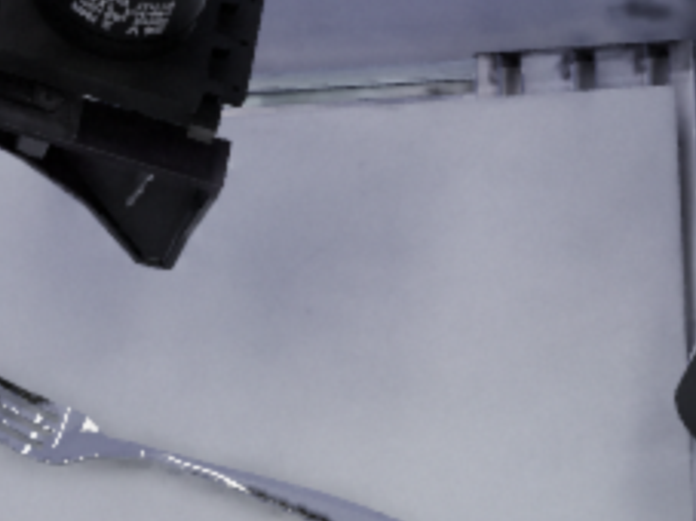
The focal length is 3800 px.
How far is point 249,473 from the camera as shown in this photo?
1.406 m

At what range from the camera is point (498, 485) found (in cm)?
140.0

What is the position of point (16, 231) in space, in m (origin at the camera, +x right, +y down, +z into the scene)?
(-0.131, -0.011, 1.506)

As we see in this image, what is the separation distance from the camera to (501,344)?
1441 millimetres

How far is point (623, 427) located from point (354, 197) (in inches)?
6.22

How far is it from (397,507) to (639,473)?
0.090m

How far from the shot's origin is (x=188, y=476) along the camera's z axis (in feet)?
4.659

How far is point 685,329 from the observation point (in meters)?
1.436

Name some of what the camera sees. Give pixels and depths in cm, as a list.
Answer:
- silver fork [68, 433]: 143.6 cm

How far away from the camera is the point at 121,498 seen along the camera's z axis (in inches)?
55.81

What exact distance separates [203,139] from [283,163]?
27.6 cm

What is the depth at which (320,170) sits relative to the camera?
150.7 centimetres

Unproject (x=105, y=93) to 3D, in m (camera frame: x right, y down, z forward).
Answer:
(-0.078, -0.054, 1.224)

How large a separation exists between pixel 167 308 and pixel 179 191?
0.203 m

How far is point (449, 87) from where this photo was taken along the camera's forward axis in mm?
1552
